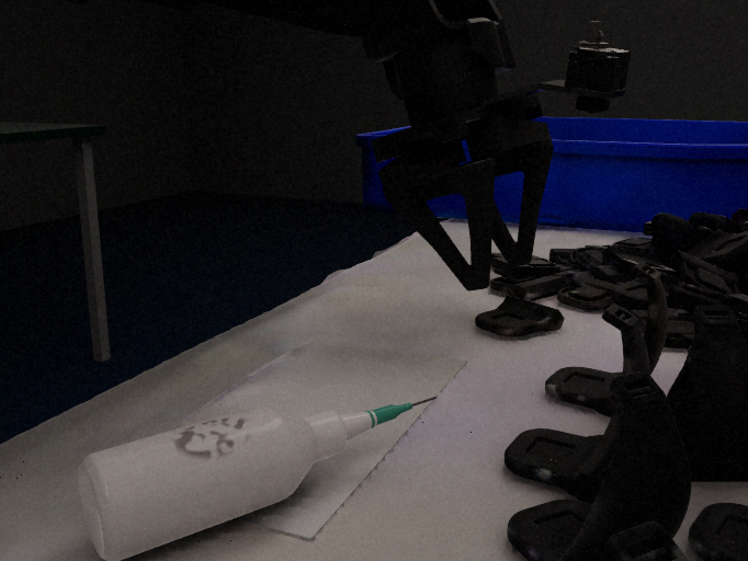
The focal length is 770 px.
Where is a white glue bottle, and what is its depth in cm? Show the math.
Position in the image: (255, 457)
Edge pixels: (84, 514), (314, 437)
Size in pixels = sqrt((314 - 84)^2 + (514 - 437)^2) = 243 px
Real size ≈ 8.0 cm
Depth = focal length * real size / size in pixels = 770 * 8.0 / 243 = 25.3 cm
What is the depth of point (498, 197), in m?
0.800
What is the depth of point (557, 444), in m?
0.314
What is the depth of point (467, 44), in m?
0.433
